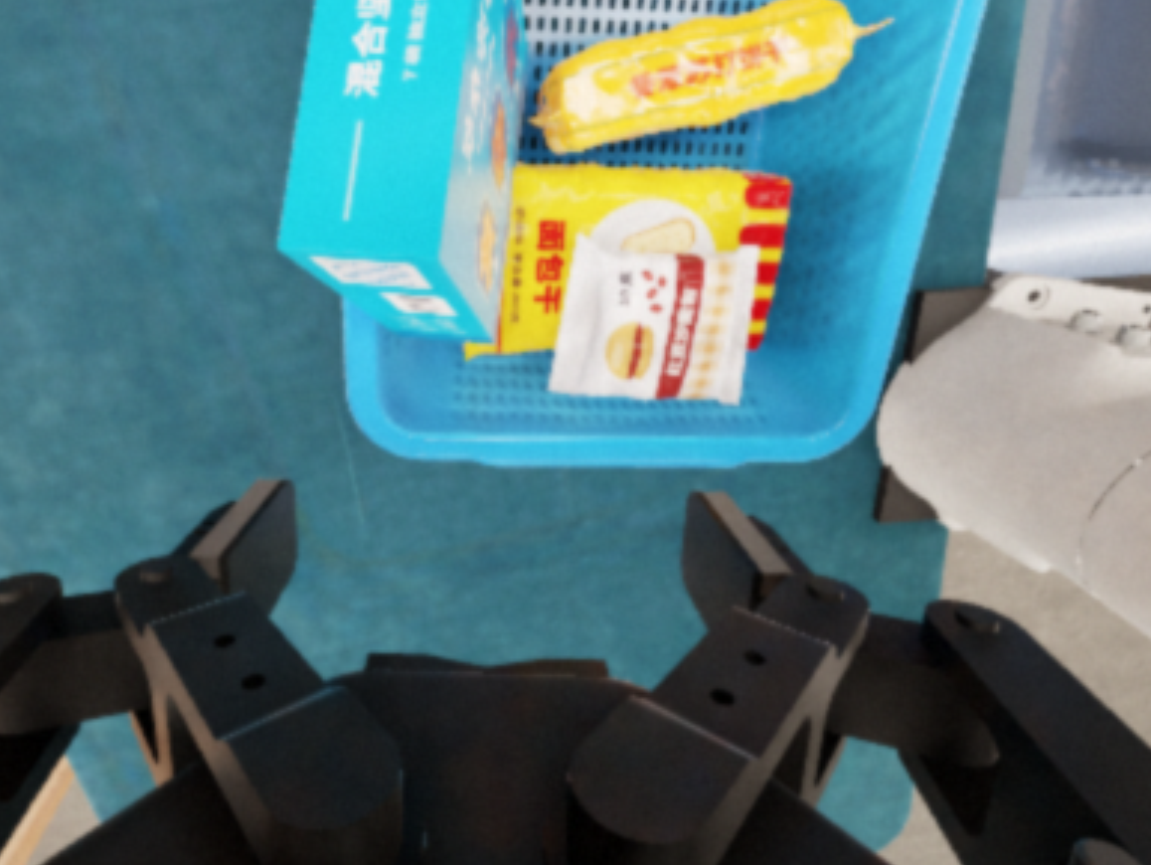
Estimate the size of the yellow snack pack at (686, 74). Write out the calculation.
Actual span ≈ 15.7 cm
Edges: (540, 108), (873, 32)
Span in pixels = √((873 − 540)² + (108 − 32)²) = 342 px
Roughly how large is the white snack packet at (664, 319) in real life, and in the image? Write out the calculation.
Actual span ≈ 9.7 cm
Edges: (563, 313), (748, 325)
Span in pixels = √((748 − 563)² + (325 − 313)²) = 185 px
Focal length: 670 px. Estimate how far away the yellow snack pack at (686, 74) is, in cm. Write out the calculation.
Depth = focal length × actual span / span in pixels = 670 × 15.7 / 342 = 30.8 cm
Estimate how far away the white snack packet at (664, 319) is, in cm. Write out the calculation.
Depth = focal length × actual span / span in pixels = 670 × 9.7 / 185 = 35.1 cm
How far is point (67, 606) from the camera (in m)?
0.102
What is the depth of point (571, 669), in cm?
8.6
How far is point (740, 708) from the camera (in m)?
0.070
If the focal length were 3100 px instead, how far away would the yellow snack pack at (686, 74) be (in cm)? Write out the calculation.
Depth = focal length × actual span / span in pixels = 3100 × 15.7 / 342 = 142.3 cm
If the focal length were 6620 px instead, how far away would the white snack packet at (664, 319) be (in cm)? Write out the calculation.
Depth = focal length × actual span / span in pixels = 6620 × 9.7 / 185 = 347.1 cm
